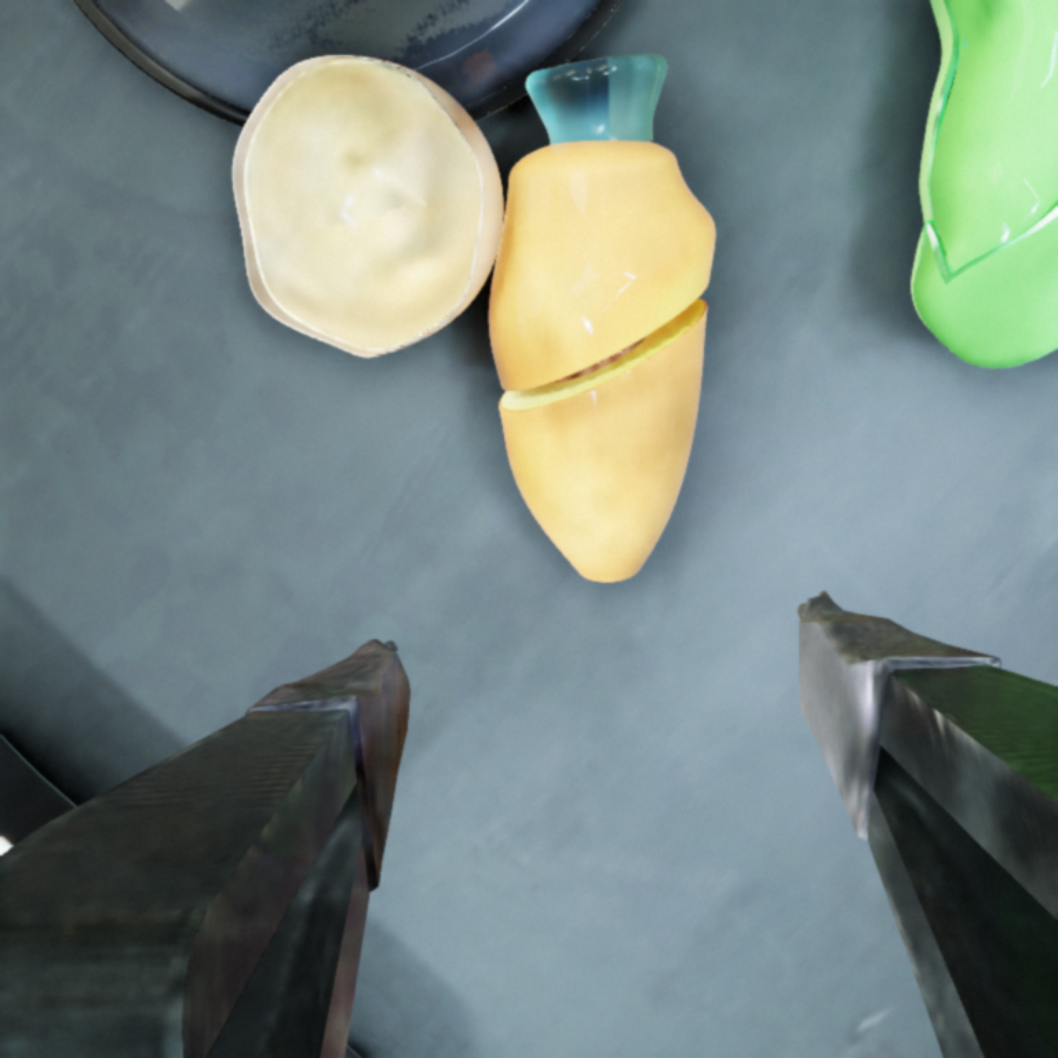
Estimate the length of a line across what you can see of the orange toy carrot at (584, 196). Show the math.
Real span ≈ 4.3 cm
Endpoints: (559, 66), (616, 352)
Apparent span = √((616 − 559)² + (352 − 66)²) = 292 px
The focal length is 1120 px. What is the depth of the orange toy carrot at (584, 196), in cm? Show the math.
Depth = focal length × real span ÷ apparent span = 1120 × 4.3 ÷ 292 = 16.5 cm
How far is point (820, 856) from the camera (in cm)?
22.2
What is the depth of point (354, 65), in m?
0.170
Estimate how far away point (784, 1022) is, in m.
0.229
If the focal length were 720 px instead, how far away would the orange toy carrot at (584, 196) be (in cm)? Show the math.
Depth = focal length × real span ÷ apparent span = 720 × 4.3 ÷ 292 = 10.6 cm
